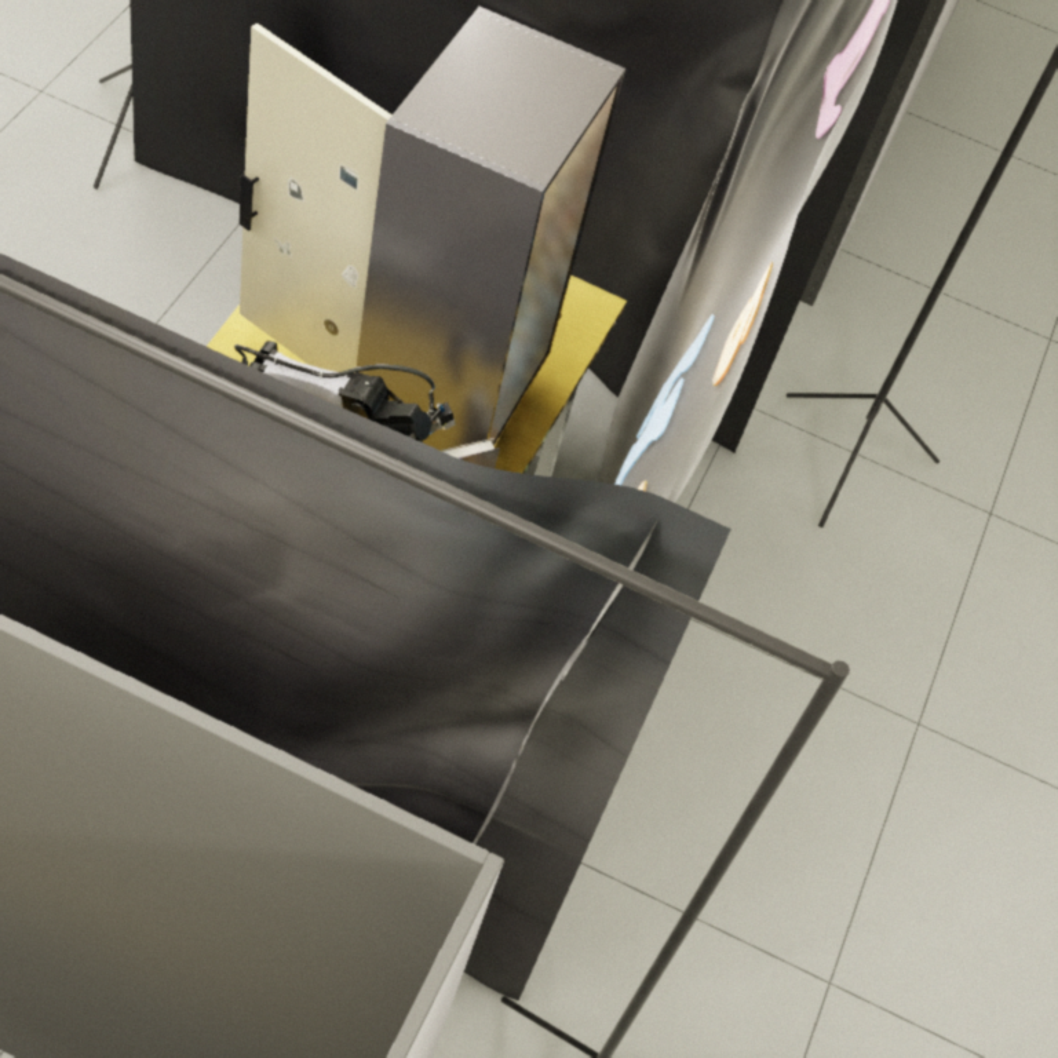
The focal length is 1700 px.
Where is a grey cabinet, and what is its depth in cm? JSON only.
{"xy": [405, 205], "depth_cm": 318.2}
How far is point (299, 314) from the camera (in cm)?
365.0
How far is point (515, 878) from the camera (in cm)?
346.3
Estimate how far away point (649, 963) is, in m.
4.009
